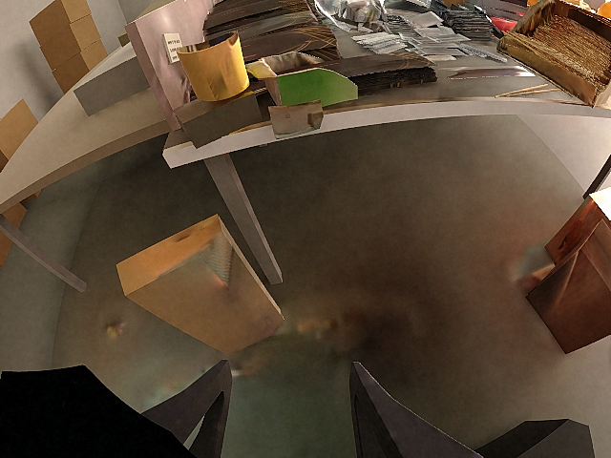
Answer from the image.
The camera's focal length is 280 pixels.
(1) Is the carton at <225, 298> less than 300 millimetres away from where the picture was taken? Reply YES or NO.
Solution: NO
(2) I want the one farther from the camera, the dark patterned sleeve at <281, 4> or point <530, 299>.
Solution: Point <530, 299>.
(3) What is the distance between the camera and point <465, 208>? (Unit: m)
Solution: Roughly 1.003 metres.
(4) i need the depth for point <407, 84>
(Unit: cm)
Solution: That's 39.5 centimetres.
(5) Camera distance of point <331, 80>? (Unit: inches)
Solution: It's 13.8 inches away.
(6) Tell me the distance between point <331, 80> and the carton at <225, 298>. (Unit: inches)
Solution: Looks like 18.0 inches.
